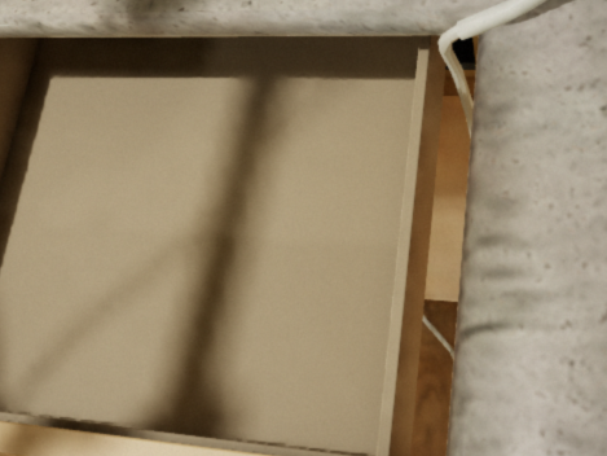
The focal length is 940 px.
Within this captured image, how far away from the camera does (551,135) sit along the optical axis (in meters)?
0.53

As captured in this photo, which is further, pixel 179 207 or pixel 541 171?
pixel 179 207

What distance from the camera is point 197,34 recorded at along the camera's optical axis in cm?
62.5

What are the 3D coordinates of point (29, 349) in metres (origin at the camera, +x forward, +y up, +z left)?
(0.703, -0.090, 0.205)

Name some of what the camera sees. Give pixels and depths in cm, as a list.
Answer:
- cabinet drawer (275,284): 67.8 cm

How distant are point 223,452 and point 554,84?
280 mm

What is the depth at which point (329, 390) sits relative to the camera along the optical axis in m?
0.64

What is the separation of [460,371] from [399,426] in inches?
3.49

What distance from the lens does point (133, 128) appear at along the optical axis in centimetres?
75.2

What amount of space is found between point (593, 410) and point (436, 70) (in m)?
0.28

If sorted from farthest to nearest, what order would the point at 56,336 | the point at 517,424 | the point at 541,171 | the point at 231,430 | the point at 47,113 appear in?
the point at 47,113 → the point at 56,336 → the point at 231,430 → the point at 541,171 → the point at 517,424

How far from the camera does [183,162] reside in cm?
73.0

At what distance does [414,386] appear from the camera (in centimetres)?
63.0

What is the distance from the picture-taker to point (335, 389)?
64.2 cm

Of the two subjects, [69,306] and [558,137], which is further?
[69,306]

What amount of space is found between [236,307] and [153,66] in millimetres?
223

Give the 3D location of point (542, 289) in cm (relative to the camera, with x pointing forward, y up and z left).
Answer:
(49.9, -3.2, -12.5)

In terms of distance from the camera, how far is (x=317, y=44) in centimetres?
74.1
